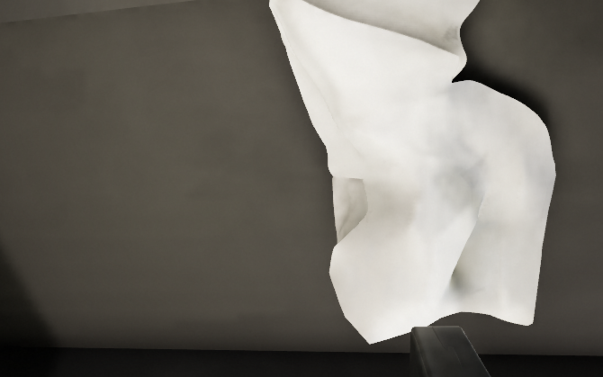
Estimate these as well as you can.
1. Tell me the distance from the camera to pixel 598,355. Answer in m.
~0.400 meters
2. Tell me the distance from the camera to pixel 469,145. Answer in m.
~0.308 meters
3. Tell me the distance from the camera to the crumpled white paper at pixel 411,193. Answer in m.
~0.295 meters
